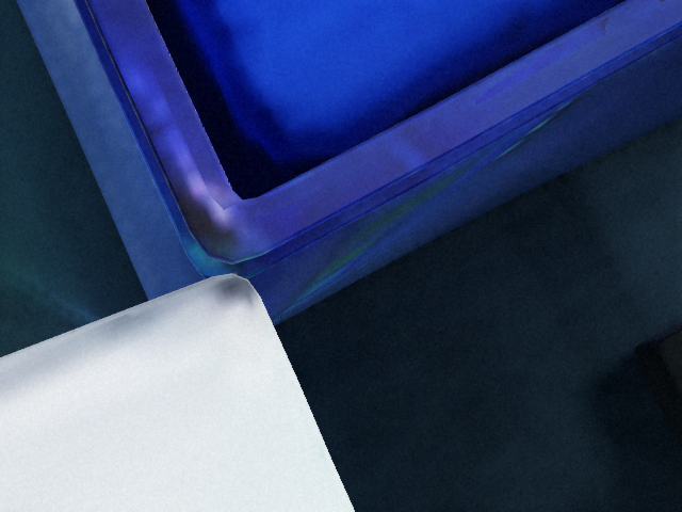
distance camera the blue plastic crate at [436, 182]
(in cm)
Answer:
About 41.2 cm.
Out of pixel [463, 57] and pixel [305, 473], which one is the farther away?
Answer:
Pixel [463, 57] is the farther one.
Check whether the distance from the camera to pixel [203, 356] is below 40 cm. Write 1 for yes and 0 for no.
Answer:
1
Estimate the distance that separates pixel [268, 222] and the blue plastic crate at [436, 182]. (in cm)
Answer:
Just about 15.1 cm.
Tell me the distance between the camera and pixel [268, 222]. (in cm)
Answer:
Looks like 27.3 cm.
What's the spatial distance between pixel [335, 118] and pixel [380, 106], in cm?
Answer:
About 1.6 cm, straight-line.
the depth at pixel [335, 118], in cm?
Answer:
About 33.1 cm.
